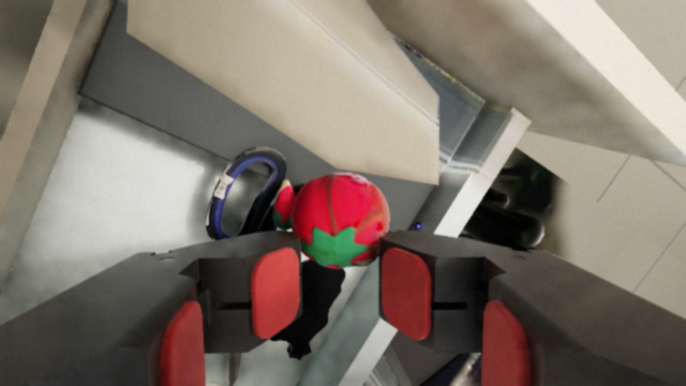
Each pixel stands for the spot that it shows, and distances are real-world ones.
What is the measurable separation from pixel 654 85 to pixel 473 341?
0.391 ft

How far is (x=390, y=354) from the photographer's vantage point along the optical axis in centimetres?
29.6

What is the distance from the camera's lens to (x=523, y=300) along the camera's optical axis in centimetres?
9.4

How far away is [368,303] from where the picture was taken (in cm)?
27.1

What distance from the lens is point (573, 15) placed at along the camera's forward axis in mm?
122

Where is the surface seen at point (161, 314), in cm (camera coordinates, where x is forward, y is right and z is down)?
(9.0, -4.4, 2.9)

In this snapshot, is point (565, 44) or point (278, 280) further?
point (278, 280)

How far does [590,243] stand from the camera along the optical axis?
1.231 metres

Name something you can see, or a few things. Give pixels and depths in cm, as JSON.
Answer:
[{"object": "red tomato pincushion", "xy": [334, 237], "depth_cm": 16.7}]

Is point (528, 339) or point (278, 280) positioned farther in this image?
point (278, 280)

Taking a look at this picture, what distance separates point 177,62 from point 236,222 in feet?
0.457

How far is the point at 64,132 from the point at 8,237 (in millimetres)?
60

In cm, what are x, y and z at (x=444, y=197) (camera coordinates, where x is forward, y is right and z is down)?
(24.7, 6.7, 0.3)

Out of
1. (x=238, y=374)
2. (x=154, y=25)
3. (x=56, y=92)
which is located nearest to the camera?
(x=154, y=25)

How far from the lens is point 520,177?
1054 mm

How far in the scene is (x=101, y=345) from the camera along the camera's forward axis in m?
0.074

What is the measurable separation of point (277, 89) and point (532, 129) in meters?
0.187

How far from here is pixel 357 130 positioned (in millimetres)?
163
